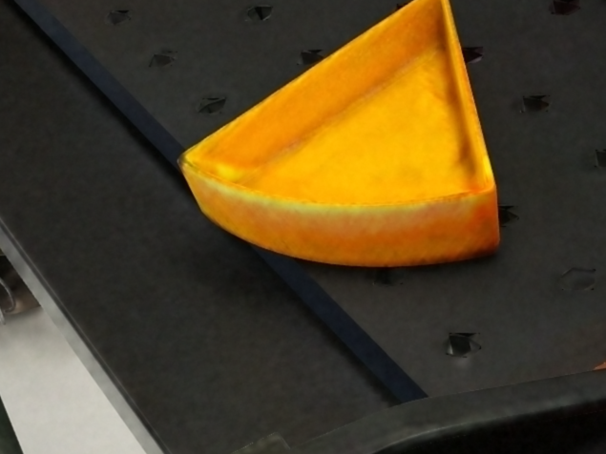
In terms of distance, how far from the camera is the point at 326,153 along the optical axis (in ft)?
1.250

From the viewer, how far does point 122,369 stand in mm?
368

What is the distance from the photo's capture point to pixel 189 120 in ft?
1.344

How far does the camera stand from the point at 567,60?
0.397m

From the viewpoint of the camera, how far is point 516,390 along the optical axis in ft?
0.943

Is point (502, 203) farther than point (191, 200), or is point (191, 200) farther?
point (191, 200)

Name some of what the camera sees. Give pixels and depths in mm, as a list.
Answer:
- orange wedge tray (362,179): 372 mm

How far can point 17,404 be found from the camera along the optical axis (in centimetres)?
144.8

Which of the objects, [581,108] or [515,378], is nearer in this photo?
[515,378]

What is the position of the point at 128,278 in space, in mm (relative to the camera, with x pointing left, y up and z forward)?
(36, -11, 390)

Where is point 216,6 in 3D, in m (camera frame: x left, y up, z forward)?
(0.021, 0.052, 0.444)

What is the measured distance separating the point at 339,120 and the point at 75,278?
0.064 m

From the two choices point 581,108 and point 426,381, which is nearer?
point 426,381

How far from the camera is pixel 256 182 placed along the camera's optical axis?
37.9cm

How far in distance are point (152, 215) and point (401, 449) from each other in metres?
0.143

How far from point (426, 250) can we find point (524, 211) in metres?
0.024

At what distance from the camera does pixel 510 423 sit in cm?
28.2
